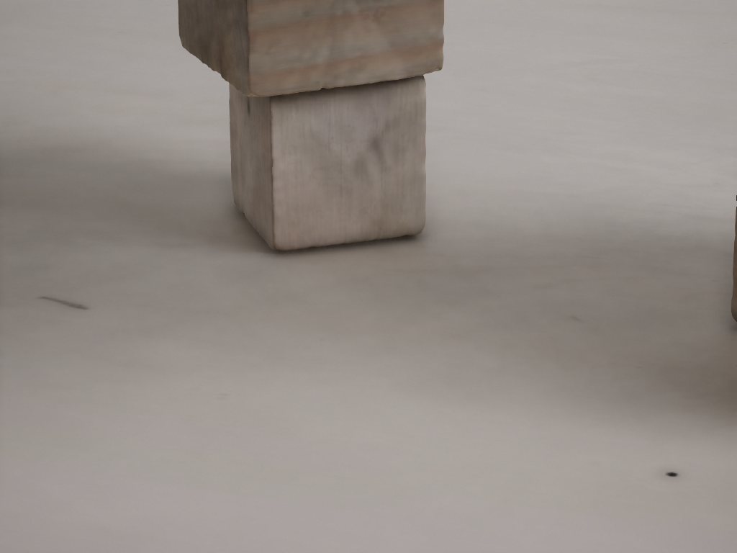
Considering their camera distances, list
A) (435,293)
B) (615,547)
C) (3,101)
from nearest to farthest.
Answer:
(615,547)
(435,293)
(3,101)

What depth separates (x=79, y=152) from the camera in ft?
2.298

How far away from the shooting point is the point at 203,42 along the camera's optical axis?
2.065 feet

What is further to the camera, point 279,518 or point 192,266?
point 192,266

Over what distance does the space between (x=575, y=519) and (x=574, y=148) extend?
0.714 feet

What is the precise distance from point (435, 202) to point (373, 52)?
61 mm

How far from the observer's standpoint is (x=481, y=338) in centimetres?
58.1

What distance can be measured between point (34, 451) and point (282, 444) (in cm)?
4.9

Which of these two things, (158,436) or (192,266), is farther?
(192,266)

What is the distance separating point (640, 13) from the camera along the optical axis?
0.822 meters

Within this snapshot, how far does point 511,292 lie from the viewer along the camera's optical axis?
606 millimetres

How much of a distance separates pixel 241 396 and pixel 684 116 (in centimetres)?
21.8

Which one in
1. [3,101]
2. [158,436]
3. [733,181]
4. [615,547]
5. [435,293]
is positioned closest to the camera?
[615,547]

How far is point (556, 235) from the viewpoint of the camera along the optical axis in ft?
2.100

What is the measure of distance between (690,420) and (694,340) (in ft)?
0.137

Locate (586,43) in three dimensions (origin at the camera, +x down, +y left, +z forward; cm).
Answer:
(-6.9, -6.5, 79.2)

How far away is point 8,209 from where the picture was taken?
2.165 feet

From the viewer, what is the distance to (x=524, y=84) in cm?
75.4

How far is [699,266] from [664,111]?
118mm

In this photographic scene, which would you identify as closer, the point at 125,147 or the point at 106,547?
the point at 106,547

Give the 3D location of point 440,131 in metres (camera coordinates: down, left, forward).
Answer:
(-0.039, -0.019, 0.715)

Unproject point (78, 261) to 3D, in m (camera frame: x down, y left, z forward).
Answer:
(-0.003, 0.068, 0.626)

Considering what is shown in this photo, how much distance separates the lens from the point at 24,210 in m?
0.659
